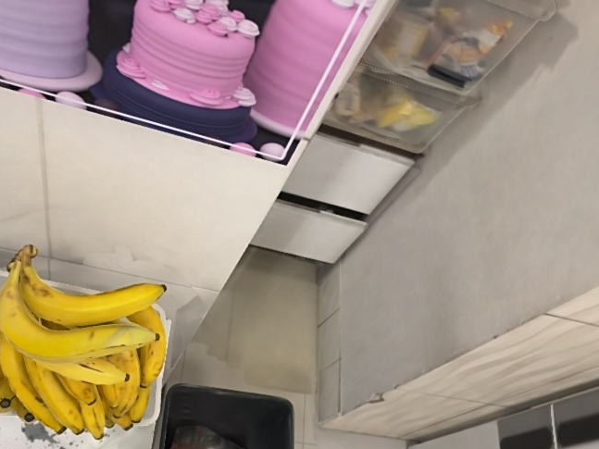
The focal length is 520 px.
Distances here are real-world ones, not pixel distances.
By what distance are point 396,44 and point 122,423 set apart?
3.158 feet

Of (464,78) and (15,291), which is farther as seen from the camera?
(464,78)

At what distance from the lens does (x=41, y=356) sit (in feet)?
1.789

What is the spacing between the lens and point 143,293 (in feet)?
2.008

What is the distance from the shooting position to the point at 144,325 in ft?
2.256

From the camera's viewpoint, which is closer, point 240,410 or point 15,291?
point 15,291

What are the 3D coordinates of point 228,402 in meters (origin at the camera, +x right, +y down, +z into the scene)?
(-0.175, 0.437, 1.233)

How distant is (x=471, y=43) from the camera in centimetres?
118.3

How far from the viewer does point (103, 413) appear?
2.165 ft

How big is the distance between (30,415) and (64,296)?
19.3 cm

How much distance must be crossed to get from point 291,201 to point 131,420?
1071 mm

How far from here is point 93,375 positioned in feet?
1.922

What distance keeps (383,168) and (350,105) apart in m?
0.253

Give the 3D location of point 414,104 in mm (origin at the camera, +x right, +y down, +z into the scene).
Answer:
(294, -306, 1359)

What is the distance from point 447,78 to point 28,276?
103.0 cm

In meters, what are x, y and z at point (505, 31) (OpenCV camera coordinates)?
(0.444, -0.412, 1.155)

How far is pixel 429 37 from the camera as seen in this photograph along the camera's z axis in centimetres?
117.6

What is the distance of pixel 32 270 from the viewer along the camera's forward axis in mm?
619

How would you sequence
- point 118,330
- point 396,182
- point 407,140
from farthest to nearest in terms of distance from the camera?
1. point 396,182
2. point 407,140
3. point 118,330

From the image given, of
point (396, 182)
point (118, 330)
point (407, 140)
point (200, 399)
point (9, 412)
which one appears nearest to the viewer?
point (118, 330)

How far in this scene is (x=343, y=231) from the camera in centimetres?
182.3

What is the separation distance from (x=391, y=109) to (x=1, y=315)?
3.525 ft

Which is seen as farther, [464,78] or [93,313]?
[464,78]
